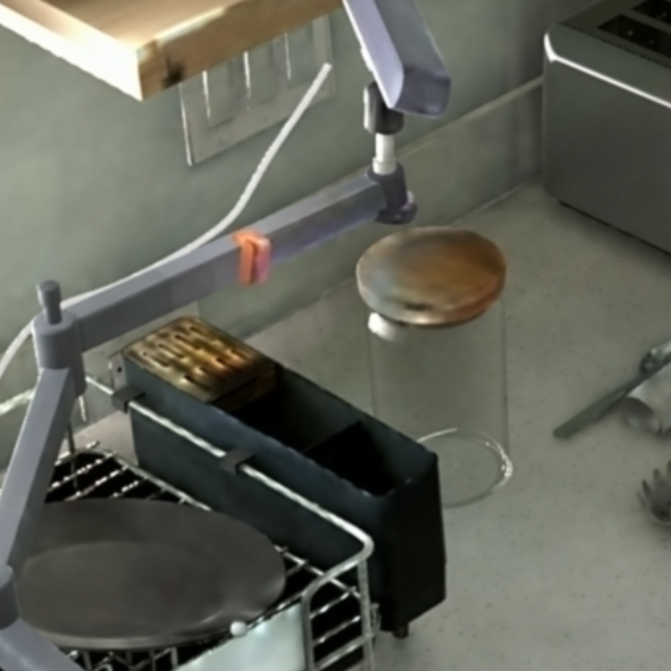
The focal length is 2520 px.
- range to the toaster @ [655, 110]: 226 cm
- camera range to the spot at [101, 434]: 219 cm
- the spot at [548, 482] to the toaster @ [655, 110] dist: 38 cm
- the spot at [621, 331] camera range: 226 cm
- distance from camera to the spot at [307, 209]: 159 cm
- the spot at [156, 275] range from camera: 154 cm
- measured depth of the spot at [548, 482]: 209 cm
